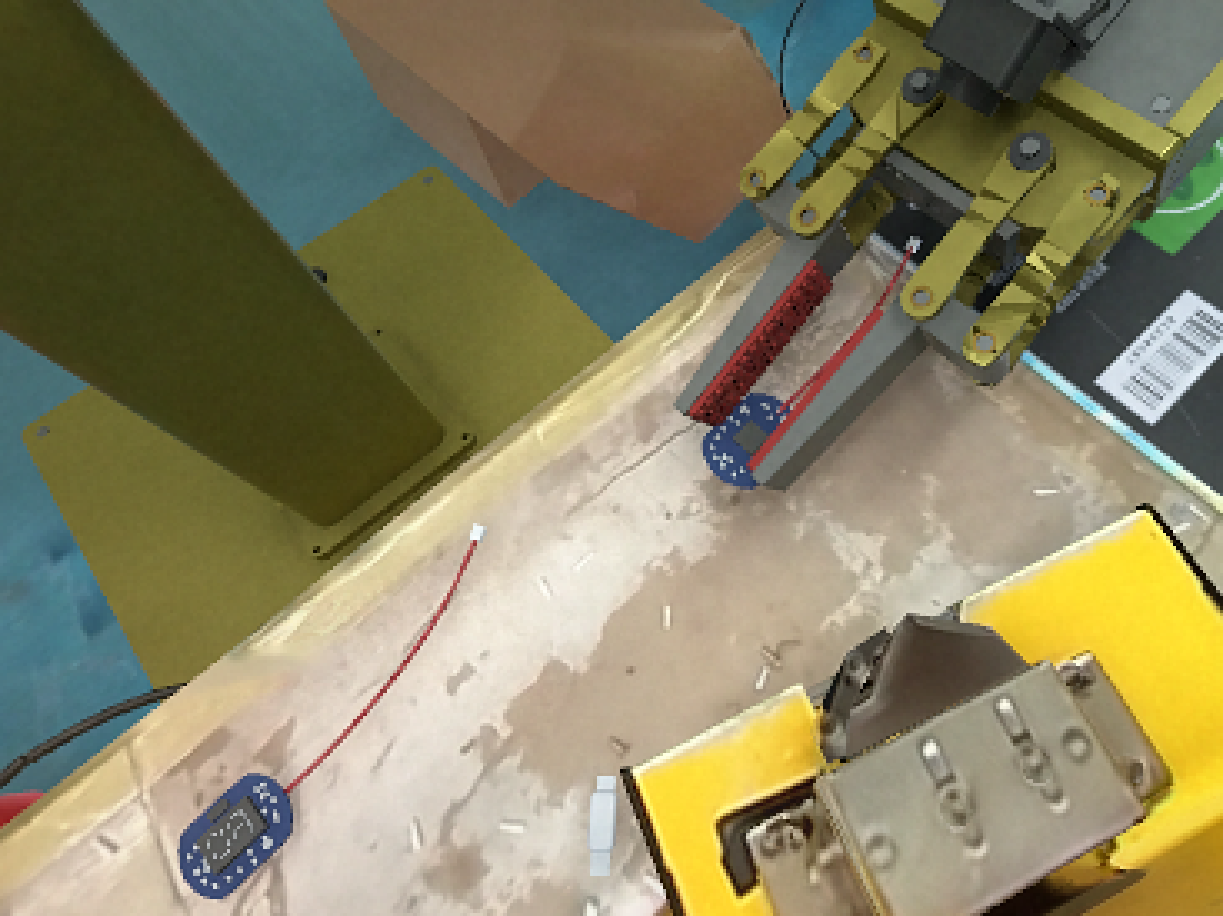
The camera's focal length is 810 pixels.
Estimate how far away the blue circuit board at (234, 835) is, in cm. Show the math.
Actual span ≈ 2.3 cm
Endpoints: (206, 807), (262, 863)
Span in the image = sqrt((262 - 206)^2 + (863 - 807)^2) = 79 px
Distance = focal length * actual span / span in the image = 810 * 2.3 / 79 = 23.6 cm
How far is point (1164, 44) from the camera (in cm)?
19.3
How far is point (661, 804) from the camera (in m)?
0.15
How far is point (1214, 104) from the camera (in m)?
0.19
